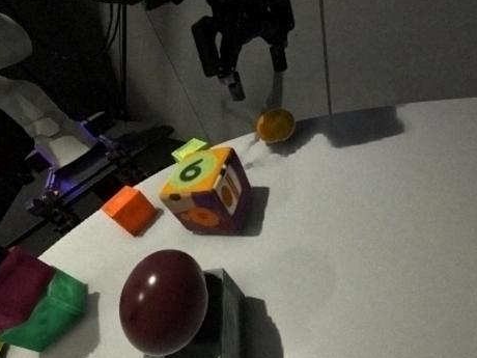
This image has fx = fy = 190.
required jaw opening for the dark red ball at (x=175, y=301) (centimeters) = 4.8
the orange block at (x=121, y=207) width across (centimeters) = 7.2
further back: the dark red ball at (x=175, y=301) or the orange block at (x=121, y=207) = orange block
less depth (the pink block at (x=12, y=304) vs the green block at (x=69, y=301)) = pink block
